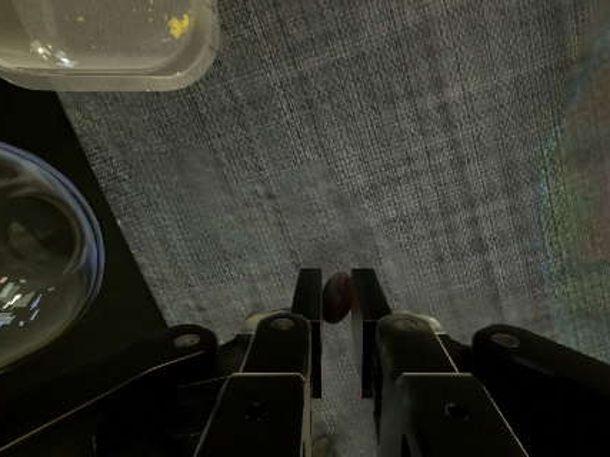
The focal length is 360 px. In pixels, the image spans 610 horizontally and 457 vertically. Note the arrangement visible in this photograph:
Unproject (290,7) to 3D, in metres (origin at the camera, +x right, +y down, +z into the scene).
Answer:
(-0.006, -0.091, 0.148)

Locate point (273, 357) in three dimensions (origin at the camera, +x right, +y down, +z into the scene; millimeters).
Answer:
(-5, 23, 64)

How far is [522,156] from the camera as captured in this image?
0.15 m

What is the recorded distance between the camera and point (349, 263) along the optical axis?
173mm

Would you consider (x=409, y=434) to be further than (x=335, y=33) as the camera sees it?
No

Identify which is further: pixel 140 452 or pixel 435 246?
pixel 435 246

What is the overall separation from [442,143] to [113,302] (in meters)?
0.18

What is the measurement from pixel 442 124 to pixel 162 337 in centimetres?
13.8

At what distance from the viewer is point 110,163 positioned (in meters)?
0.17

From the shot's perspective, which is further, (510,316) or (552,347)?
(510,316)

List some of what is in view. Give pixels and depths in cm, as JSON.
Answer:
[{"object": "almond", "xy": [336, 287], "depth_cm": 11.5}]

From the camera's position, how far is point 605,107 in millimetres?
147

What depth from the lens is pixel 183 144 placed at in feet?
0.54

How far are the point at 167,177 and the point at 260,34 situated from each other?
0.07 metres

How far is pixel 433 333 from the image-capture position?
0.07 meters

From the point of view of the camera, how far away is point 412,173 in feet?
0.53

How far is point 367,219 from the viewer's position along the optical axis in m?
0.17

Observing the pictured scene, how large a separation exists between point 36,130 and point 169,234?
7.4 cm
